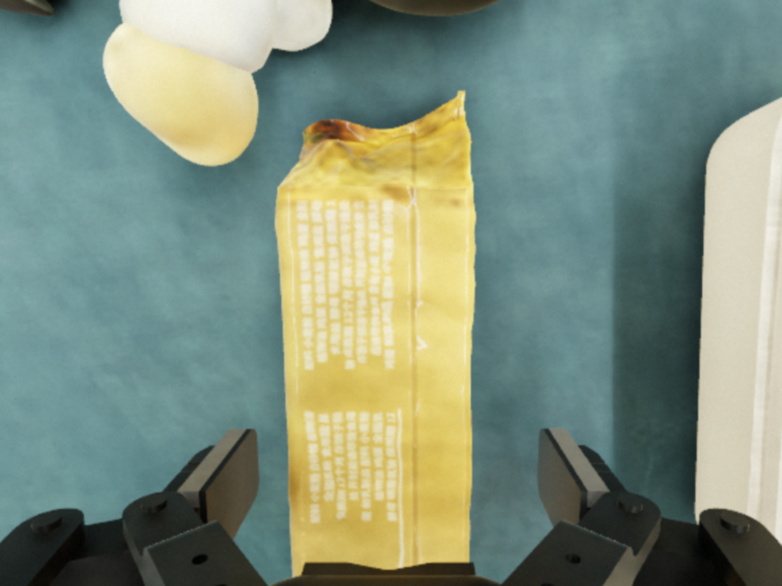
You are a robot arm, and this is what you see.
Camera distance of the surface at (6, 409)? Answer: roughly 18.4 cm
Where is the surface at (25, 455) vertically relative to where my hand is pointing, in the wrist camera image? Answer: 1.6 cm down
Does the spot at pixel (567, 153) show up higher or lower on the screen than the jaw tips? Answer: higher
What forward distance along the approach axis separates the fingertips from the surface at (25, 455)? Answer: roughly 2.7 cm
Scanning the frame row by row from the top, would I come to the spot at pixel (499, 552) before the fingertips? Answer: no
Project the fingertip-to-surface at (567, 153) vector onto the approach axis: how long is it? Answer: roughly 2.4 cm
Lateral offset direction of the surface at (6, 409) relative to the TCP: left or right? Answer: left
